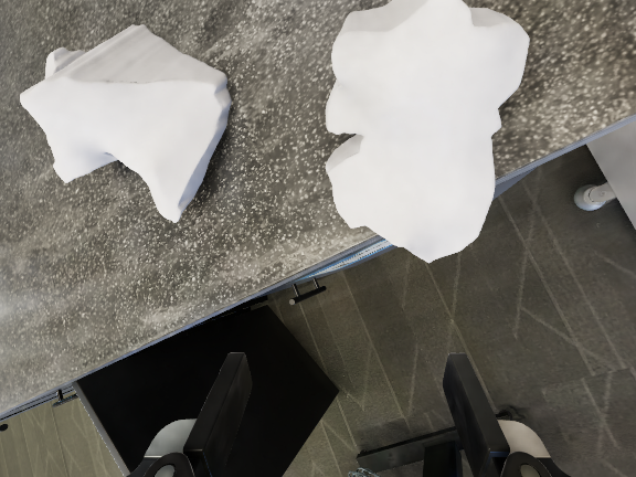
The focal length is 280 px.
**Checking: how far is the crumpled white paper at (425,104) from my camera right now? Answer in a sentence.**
Looking through the camera, the crumpled white paper at (425,104) is about 10.6 cm away.

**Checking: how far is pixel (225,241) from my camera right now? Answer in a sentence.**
Looking through the camera, pixel (225,241) is about 24.1 cm away.

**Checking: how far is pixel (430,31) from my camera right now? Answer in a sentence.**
Looking through the camera, pixel (430,31) is about 9.8 cm away.

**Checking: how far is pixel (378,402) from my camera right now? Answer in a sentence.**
Looking through the camera, pixel (378,402) is about 104.5 cm away.

